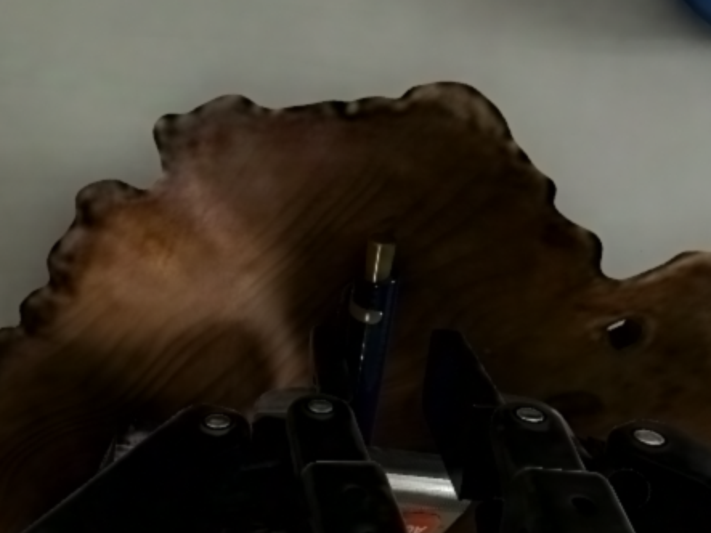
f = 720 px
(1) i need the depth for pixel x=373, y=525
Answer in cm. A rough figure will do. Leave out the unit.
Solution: 9
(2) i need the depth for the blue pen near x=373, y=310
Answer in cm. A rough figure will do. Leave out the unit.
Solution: 18
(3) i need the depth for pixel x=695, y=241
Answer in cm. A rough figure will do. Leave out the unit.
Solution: 24
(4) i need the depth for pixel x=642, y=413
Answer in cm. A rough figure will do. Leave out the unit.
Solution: 20
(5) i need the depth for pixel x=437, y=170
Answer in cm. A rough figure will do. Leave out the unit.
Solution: 16
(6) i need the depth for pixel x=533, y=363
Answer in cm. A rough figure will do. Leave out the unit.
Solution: 19
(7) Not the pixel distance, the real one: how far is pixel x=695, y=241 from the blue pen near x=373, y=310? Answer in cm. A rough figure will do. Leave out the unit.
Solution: 12
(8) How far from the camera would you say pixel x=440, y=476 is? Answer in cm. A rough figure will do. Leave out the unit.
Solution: 19
